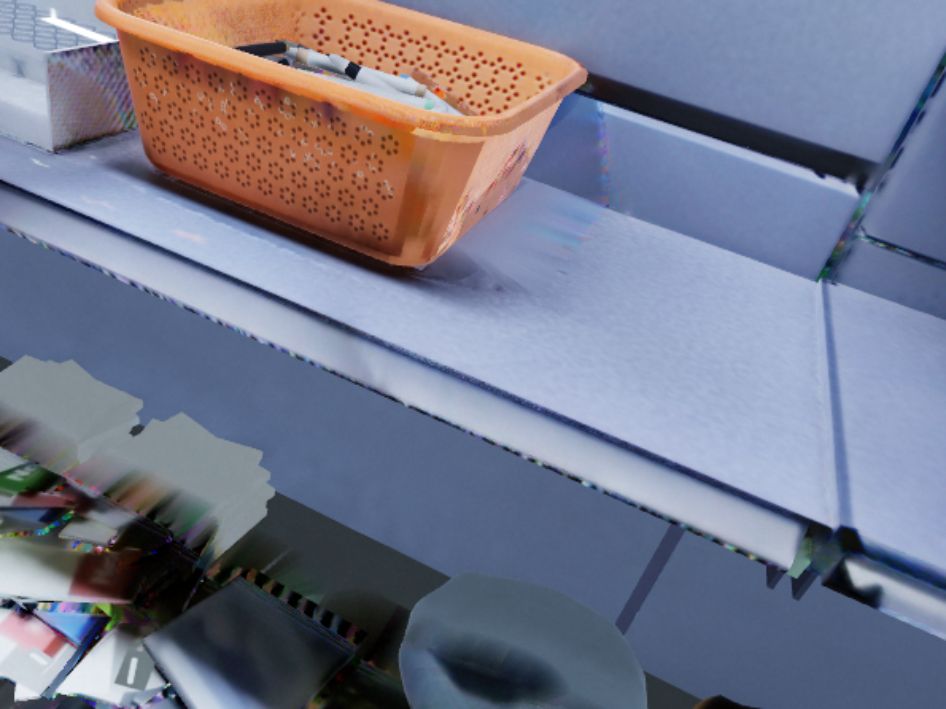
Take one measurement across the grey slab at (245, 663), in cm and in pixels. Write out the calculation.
Physical span ≈ 15.4 cm
Opposite edges: (187, 707), (323, 607)
Span in pixels = √((323 − 187)² + (707 − 607)²) = 169 px
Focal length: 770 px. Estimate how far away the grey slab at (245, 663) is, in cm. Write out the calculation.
Distance = focal length × physical span / span in pixels = 770 × 15.4 / 169 = 70.2 cm
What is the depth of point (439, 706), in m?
0.60
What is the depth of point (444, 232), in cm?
44.6
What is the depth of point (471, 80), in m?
0.59
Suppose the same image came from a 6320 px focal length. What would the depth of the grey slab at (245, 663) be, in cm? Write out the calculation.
Distance = focal length × physical span / span in pixels = 6320 × 15.4 / 169 = 575.9 cm
